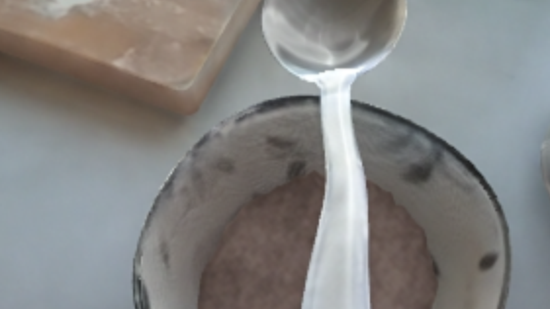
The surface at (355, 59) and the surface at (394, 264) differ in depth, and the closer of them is the surface at (355, 59).
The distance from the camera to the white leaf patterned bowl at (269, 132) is 301 millimeters.
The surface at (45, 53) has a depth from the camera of 357 millimeters.
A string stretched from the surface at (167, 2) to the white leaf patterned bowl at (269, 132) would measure 89 millimeters.
